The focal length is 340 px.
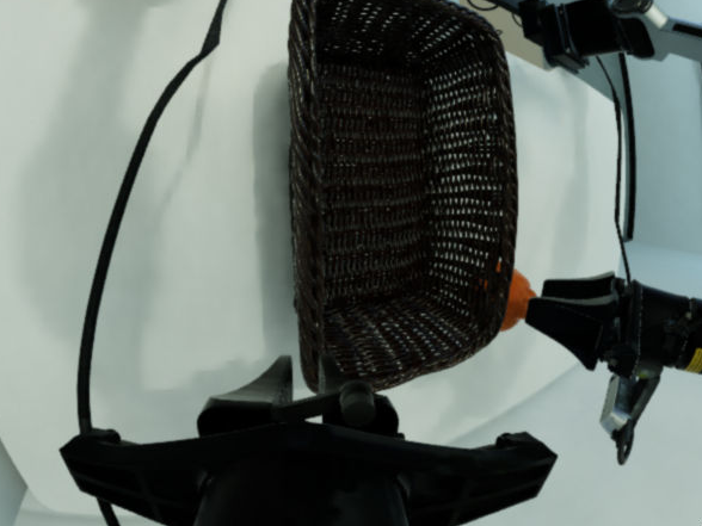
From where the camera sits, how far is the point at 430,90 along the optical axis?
0.295 metres

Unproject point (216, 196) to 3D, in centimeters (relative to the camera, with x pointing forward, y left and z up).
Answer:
(25.2, 10.9, 5.3)

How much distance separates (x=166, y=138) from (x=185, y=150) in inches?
0.75

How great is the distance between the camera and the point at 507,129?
247 mm

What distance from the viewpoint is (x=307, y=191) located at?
0.589 ft

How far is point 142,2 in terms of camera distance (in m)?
0.180

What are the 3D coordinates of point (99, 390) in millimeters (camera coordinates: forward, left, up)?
(235, 228, -127)

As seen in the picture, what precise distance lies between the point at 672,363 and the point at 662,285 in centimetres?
172.5

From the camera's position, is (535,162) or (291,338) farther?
(535,162)

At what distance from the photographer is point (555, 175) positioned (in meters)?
0.458

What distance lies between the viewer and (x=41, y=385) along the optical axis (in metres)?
0.206

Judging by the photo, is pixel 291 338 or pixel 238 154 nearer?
pixel 238 154

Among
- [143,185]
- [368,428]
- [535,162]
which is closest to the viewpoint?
[368,428]

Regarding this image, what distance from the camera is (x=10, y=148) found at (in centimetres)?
15.8

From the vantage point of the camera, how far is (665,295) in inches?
7.02

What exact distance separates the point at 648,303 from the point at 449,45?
0.883 feet

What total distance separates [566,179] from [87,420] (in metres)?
0.634
